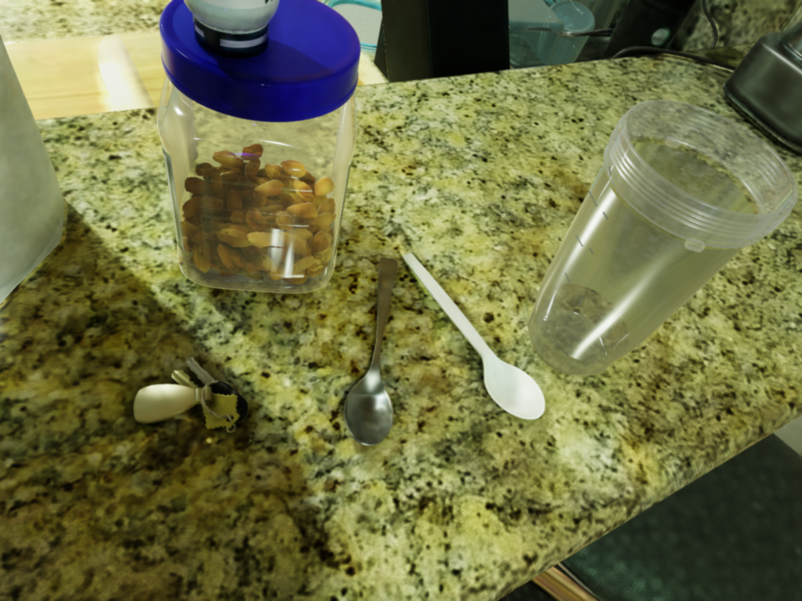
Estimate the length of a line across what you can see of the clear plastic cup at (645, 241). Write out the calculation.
Real size ~ 9.1 cm
Endpoints: (594, 181), (693, 296)
Size in the image = sqrt((693 - 594)**2 + (296 - 181)**2) = 152 px
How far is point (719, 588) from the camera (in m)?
0.697
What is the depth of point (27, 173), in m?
0.368
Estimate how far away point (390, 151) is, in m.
0.565
